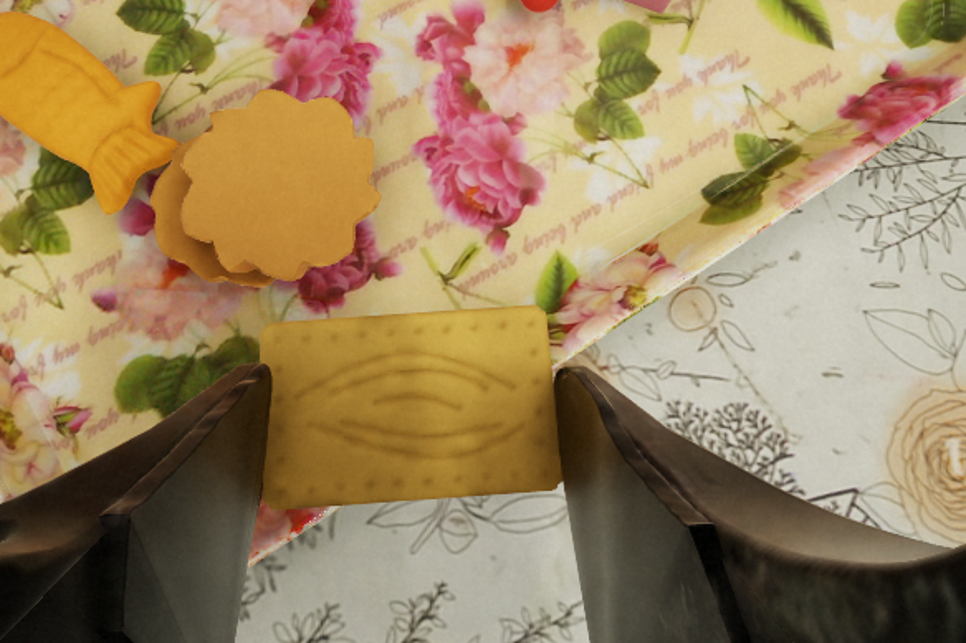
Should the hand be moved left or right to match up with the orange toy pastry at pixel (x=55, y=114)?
Looks like left.

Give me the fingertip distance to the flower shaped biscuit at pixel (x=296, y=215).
I estimate 5.3 cm.

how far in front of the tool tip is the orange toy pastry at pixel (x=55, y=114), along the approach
Roughly 7.4 cm ahead of the tips.

